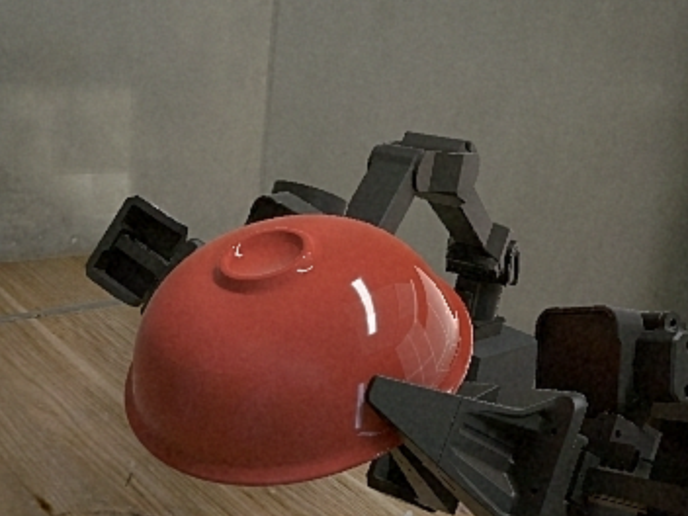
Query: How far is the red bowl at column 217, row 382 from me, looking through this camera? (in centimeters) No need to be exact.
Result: Roughly 29 cm
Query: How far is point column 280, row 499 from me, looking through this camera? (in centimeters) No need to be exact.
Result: Roughly 60 cm
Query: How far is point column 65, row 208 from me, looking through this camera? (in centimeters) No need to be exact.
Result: Roughly 112 cm
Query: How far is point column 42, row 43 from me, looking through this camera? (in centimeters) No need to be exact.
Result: Roughly 104 cm
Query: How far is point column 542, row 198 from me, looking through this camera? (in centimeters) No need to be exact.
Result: Roughly 195 cm
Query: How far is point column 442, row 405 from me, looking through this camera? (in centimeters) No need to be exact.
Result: Roughly 29 cm
